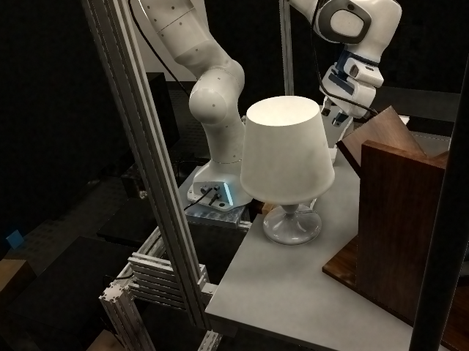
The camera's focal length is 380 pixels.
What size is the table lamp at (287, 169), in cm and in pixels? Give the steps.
Actual size ≈ 31.3 cm
Opposite edges: (287, 95), (287, 245)
Size in the image = 245 − 95 = 150 px
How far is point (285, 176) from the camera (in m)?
0.678
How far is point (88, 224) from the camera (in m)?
2.398
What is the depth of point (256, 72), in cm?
166.5
